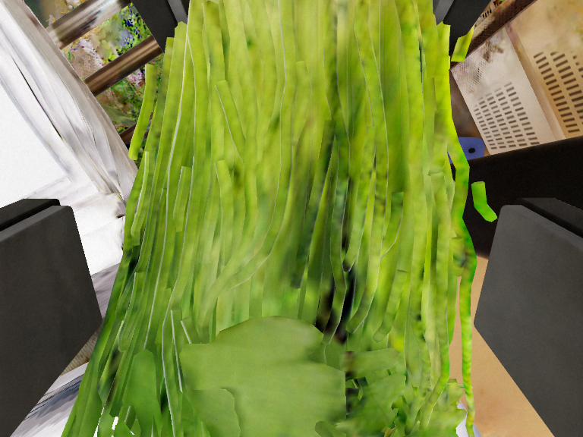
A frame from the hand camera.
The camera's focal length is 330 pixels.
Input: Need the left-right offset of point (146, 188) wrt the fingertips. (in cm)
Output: Left by 3.7 cm.
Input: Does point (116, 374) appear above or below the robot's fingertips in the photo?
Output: Below.
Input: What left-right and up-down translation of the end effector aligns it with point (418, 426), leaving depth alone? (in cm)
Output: Right by 3.7 cm, then down by 5.6 cm.
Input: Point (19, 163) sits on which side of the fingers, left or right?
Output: Left.
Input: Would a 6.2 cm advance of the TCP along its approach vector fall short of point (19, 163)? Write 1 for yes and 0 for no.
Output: 1
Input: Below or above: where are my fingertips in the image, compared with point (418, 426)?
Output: Above.
